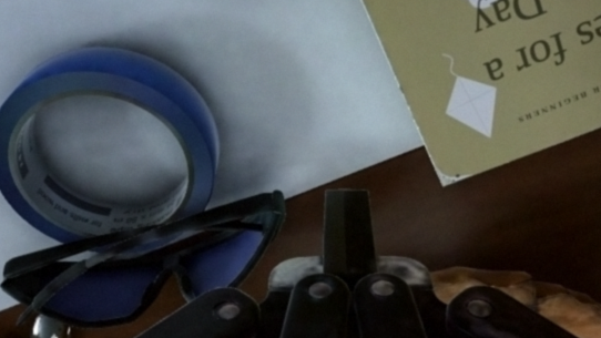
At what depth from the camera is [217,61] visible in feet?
0.93

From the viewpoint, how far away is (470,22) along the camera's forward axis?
0.24m

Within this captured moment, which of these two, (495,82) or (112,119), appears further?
(112,119)

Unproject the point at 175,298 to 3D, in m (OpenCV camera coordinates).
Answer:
(-0.067, 0.070, 0.361)

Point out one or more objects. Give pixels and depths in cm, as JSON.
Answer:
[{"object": "sunglasses", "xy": [101, 294], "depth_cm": 33.2}, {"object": "blue tape roll", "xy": [17, 184], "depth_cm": 28.9}]

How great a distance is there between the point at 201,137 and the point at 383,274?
15.7cm

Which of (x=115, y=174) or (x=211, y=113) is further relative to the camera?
(x=115, y=174)

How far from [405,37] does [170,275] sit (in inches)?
6.86

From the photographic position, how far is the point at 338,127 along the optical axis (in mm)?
303

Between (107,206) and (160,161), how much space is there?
3.6 cm

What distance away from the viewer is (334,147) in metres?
0.31

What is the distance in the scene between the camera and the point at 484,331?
0.398 ft

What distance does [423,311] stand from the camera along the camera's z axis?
134 millimetres

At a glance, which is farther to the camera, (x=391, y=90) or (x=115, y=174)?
(x=115, y=174)

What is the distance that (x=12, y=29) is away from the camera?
0.28 m

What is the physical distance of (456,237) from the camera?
340 mm

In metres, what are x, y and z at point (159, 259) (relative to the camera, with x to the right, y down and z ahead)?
(-0.072, 0.046, 0.342)

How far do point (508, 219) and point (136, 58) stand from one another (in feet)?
0.65
